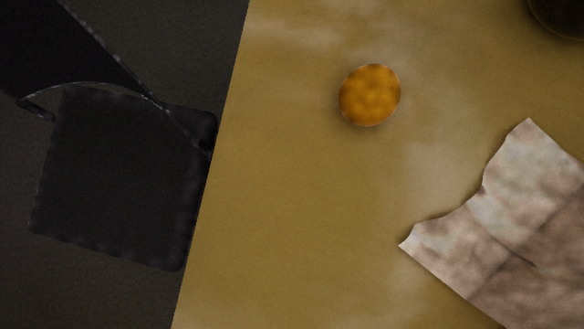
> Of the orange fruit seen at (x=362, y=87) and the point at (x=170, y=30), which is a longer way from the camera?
point at (x=170, y=30)
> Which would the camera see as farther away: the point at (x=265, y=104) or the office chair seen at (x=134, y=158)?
office chair seen at (x=134, y=158)
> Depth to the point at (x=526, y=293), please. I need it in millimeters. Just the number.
241
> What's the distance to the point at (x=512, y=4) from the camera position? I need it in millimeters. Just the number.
307
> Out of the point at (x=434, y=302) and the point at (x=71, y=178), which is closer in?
point at (x=434, y=302)
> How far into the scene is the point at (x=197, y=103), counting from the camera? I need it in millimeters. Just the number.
1397
